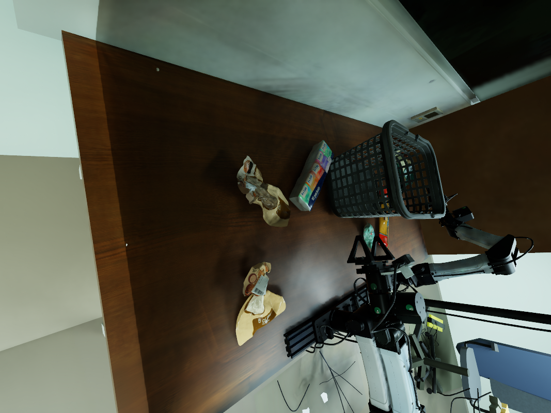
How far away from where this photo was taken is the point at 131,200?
47.6cm

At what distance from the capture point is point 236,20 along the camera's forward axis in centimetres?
50.2

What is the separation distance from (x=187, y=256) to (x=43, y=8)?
1.668 feet

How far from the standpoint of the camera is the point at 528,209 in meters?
1.194

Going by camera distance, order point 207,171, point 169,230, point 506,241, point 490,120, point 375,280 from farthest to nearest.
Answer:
point 490,120, point 506,241, point 375,280, point 207,171, point 169,230

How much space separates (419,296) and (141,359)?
62.7 cm

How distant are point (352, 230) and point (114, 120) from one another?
867 millimetres

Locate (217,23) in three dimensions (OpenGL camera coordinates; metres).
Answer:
(-0.122, 0.382, -0.500)

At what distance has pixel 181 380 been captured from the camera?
1.575 feet

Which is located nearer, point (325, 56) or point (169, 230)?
point (169, 230)

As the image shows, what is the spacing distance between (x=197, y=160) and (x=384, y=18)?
22.06 inches

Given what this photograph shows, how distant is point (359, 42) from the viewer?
25.29 inches

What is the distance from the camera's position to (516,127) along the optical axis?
1197 millimetres

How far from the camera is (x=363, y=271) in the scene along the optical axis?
658 millimetres

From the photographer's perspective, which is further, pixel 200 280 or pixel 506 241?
pixel 506 241

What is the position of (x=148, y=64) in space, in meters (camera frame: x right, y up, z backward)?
(-0.292, 0.326, -0.547)

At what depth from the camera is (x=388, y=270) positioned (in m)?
0.667
